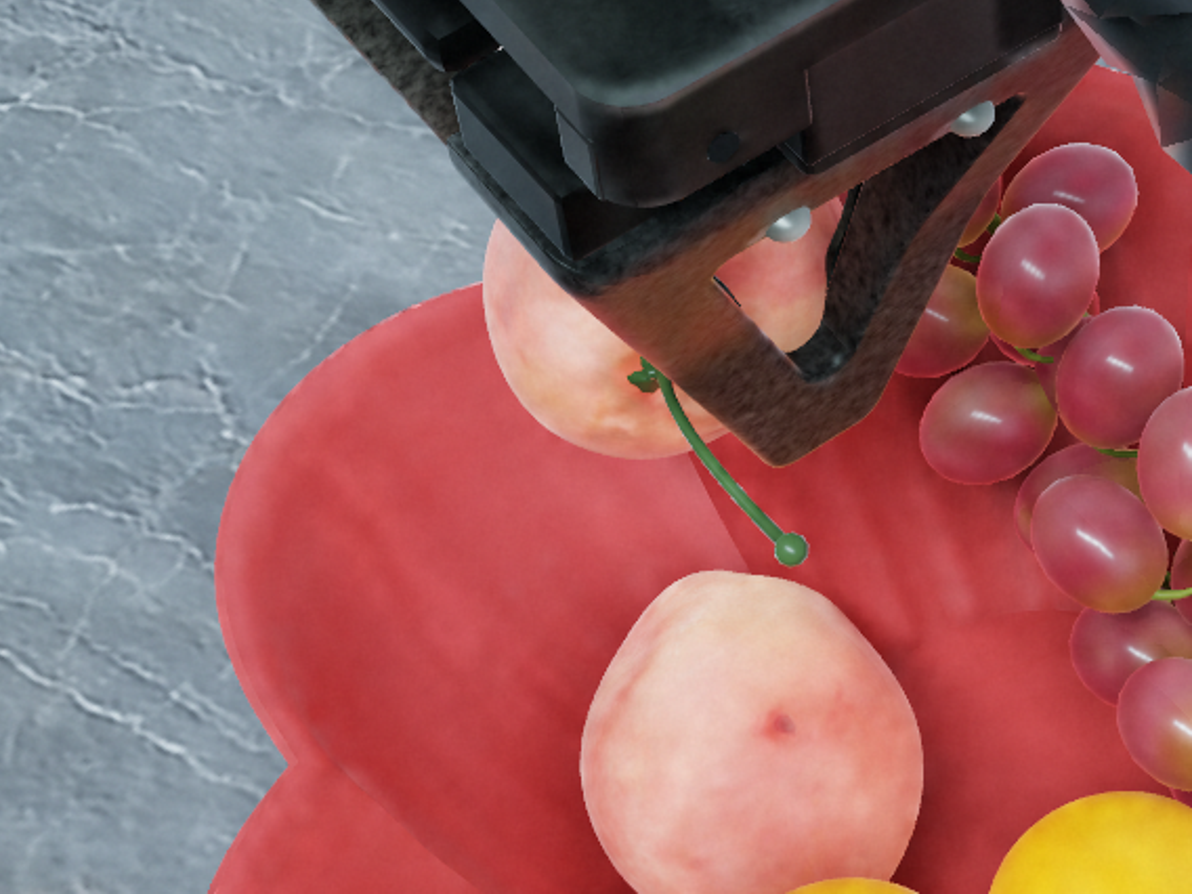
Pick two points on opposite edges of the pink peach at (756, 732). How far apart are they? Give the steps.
Actual span ≈ 3.9 cm
Edge pixels: (583, 732), (918, 732)
Span in pixels = 918 - 583 = 335 px
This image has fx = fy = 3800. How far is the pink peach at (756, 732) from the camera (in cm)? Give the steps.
Distance = focal length * actual span / span in pixels = 3800 * 3.9 / 335 = 44.2 cm
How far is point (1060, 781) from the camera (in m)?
0.481
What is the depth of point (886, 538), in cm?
49.8
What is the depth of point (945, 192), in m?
0.381
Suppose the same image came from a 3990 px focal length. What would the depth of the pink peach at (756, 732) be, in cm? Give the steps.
Distance = focal length * actual span / span in pixels = 3990 * 3.9 / 335 = 46.5 cm
